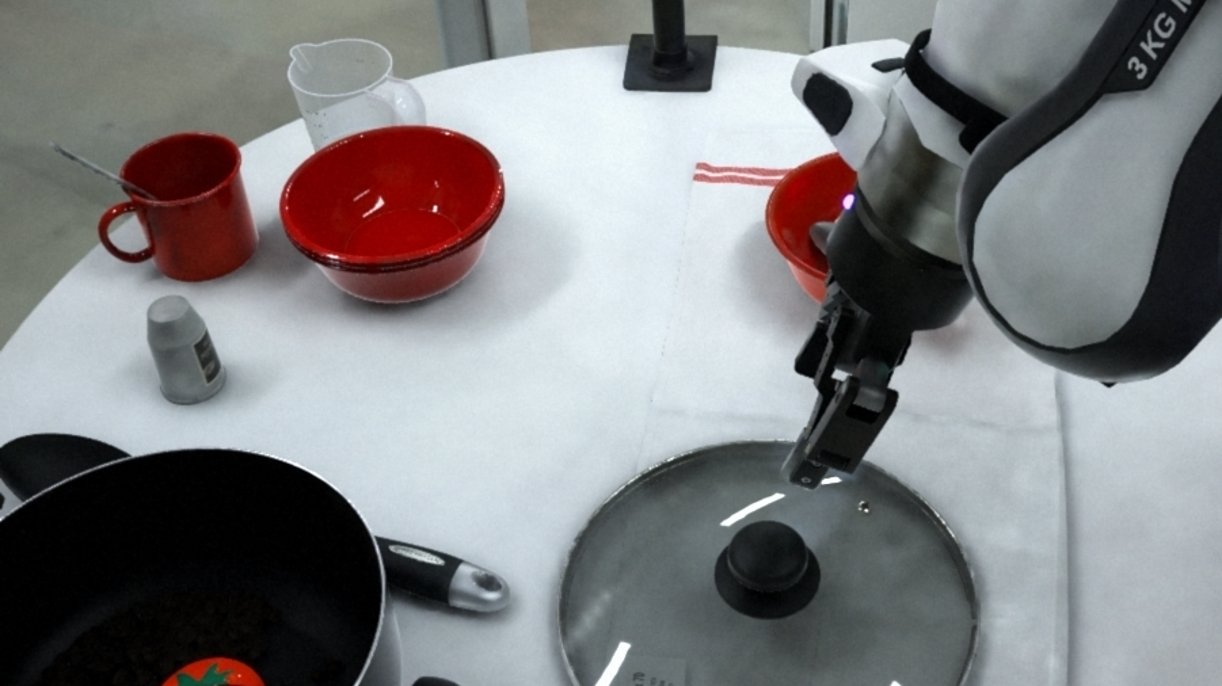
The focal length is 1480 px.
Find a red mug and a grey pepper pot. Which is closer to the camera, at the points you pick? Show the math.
Red mug: pixel (204, 190), depth ~ 115.1 cm
Grey pepper pot: pixel (183, 343), depth ~ 98.7 cm
Compare the depths: 98.7 < 115.1
Closer to the camera: grey pepper pot
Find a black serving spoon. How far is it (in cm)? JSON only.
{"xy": [469, 593], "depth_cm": 87.0}
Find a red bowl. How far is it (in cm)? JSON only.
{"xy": [431, 279], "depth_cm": 106.1}
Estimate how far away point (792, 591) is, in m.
0.838
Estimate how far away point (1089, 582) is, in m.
0.889
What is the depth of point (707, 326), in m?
1.061
